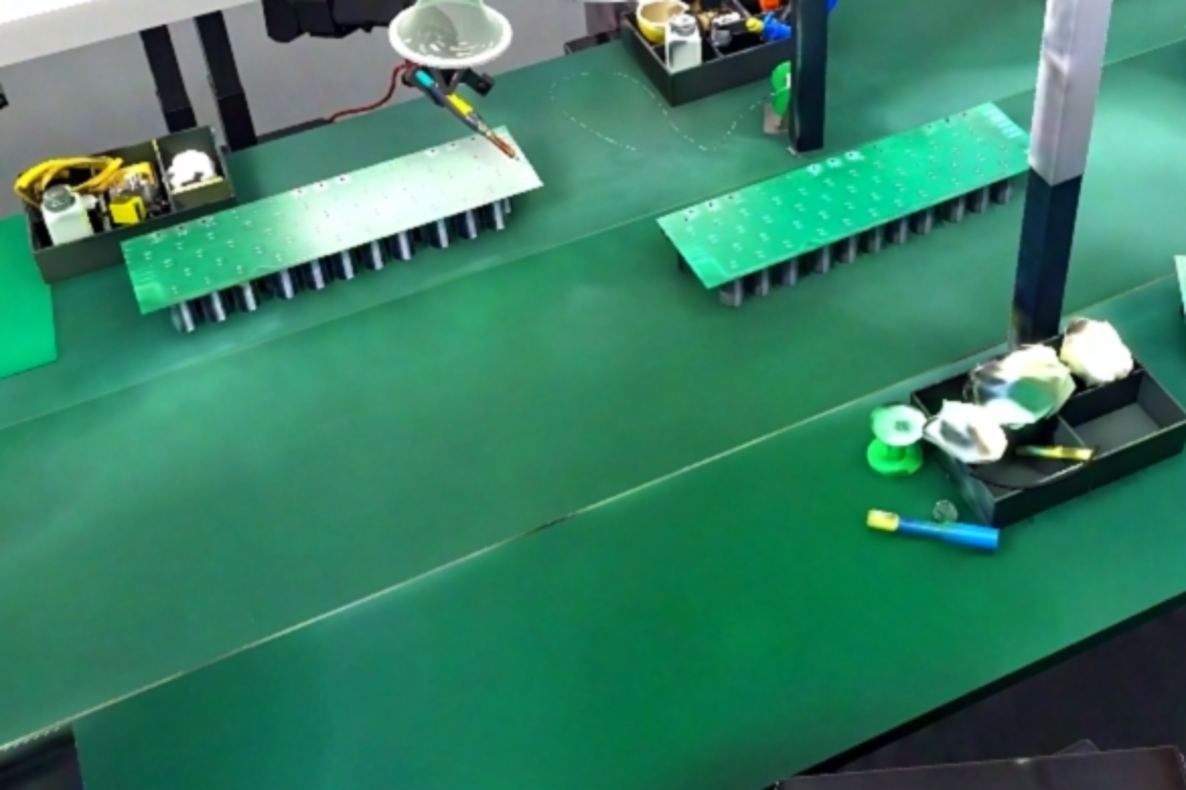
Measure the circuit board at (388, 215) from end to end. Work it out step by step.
Real size ≈ 58.7 cm
Endpoints: (136, 292), (534, 171)
Apparent size = √((534 − 136)² + (292 − 171)²) = 416 px
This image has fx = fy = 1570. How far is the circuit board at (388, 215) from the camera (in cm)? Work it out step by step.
Depth = focal length × real size / apparent size = 1570 × 58.7 / 416 = 221.5 cm
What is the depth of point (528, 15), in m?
4.110
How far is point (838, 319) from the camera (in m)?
2.207
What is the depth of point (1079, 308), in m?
2.214
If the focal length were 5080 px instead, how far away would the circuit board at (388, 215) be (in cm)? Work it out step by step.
Depth = focal length × real size / apparent size = 5080 × 58.7 / 416 = 716.8 cm
